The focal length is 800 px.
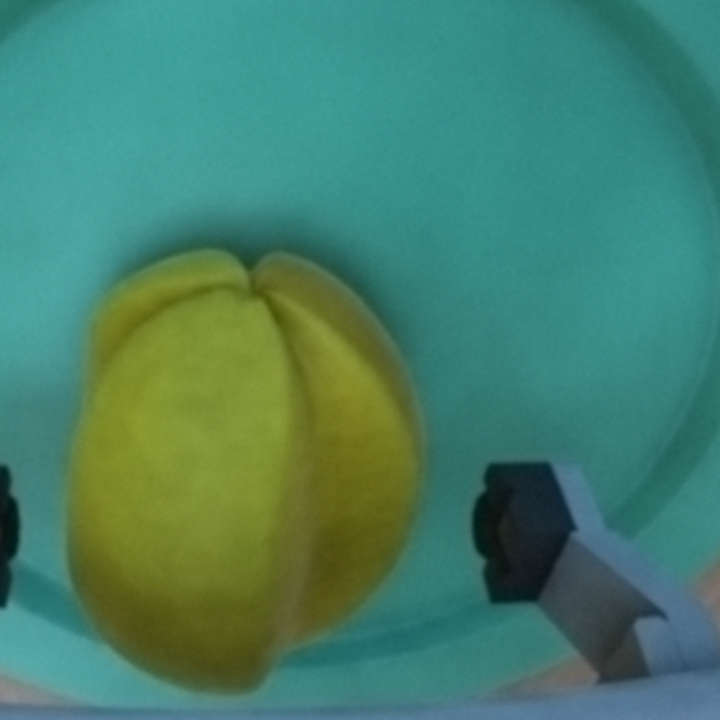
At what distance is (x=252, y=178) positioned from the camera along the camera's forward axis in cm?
12.8

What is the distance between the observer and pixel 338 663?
0.208 metres

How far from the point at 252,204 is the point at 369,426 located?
1.79 inches

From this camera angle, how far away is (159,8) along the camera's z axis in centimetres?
10.9

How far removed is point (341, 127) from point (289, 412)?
5.3cm

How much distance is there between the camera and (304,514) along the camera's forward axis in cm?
10.7

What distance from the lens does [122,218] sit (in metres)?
0.129

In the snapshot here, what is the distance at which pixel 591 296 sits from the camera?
15.2cm

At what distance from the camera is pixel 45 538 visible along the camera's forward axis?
6.84 inches

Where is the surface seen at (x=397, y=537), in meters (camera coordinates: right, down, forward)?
(0.006, 0.028, 0.127)

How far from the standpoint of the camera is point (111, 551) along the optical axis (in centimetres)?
9.8

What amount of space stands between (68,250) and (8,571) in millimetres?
56

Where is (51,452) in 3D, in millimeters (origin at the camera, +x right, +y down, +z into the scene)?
(-64, 19, 158)

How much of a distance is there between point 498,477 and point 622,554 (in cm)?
2.3

